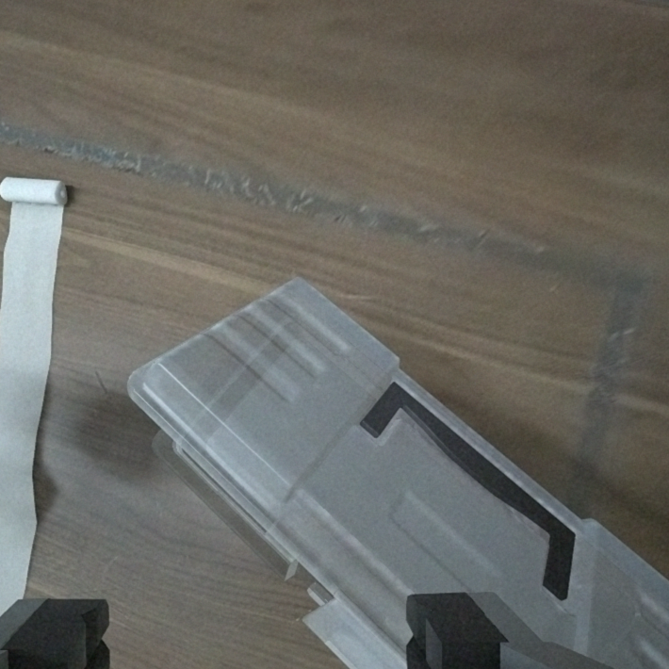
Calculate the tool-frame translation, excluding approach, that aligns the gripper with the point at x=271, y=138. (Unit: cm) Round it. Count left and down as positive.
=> -1, -24
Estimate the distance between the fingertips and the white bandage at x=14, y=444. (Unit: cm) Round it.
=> 37
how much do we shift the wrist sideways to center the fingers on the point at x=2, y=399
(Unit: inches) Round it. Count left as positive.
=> 9
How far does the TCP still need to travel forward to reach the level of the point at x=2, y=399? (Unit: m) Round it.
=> 0.32
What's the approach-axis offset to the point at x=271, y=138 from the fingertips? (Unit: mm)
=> 334
